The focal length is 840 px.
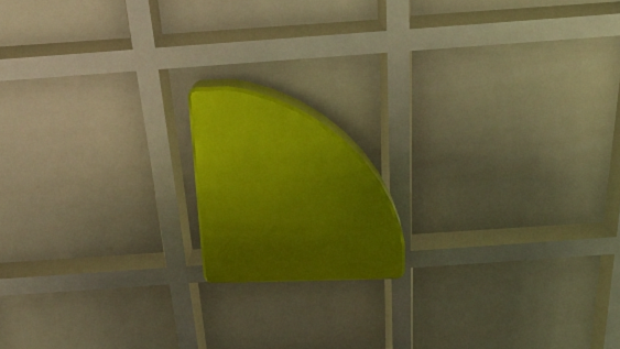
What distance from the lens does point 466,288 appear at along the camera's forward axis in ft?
0.38

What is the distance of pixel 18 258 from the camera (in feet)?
0.36

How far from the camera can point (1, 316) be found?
11.5 cm

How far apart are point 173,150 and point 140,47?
1.4cm

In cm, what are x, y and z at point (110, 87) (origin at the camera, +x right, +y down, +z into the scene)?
(-2.4, -1.1, 10.1)

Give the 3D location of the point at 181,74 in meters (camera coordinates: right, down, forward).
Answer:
(-0.016, -0.012, 0.101)

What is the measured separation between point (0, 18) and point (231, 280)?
0.04 m

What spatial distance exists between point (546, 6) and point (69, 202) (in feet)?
0.21

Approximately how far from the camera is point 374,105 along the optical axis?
0.10m

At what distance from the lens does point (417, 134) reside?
0.10 metres

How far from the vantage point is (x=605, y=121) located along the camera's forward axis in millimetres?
106

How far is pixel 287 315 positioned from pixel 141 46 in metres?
0.04

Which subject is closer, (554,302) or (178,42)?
(178,42)

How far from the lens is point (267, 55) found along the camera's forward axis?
97 mm

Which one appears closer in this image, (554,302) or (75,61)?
(75,61)

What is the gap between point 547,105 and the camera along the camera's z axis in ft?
0.34

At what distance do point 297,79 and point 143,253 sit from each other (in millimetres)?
32

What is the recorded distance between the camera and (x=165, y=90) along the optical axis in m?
0.10

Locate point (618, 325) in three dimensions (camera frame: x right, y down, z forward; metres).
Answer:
(0.042, 0.021, 0.115)
